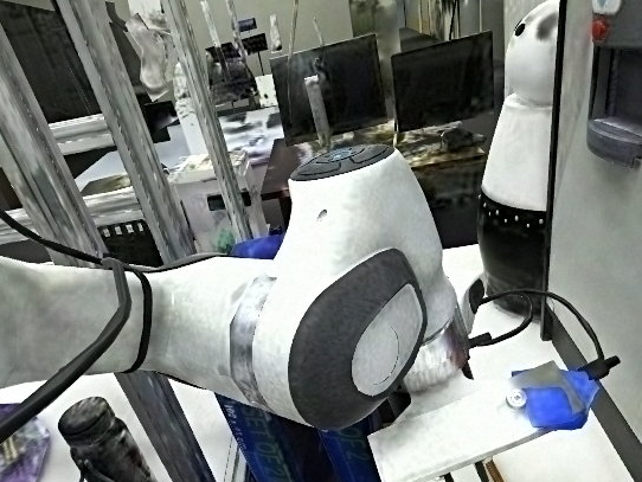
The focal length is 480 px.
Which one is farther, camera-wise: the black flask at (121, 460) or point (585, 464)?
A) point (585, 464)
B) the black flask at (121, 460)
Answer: B) the black flask at (121, 460)
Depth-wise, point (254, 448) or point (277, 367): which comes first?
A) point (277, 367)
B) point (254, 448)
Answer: A) point (277, 367)
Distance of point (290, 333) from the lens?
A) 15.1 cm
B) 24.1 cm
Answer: B) 24.1 cm
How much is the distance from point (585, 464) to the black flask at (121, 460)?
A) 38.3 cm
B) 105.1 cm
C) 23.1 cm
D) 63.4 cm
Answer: D) 63.4 cm
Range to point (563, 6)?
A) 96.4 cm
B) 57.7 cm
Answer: B) 57.7 cm
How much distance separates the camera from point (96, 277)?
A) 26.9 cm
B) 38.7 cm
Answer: A) 26.9 cm
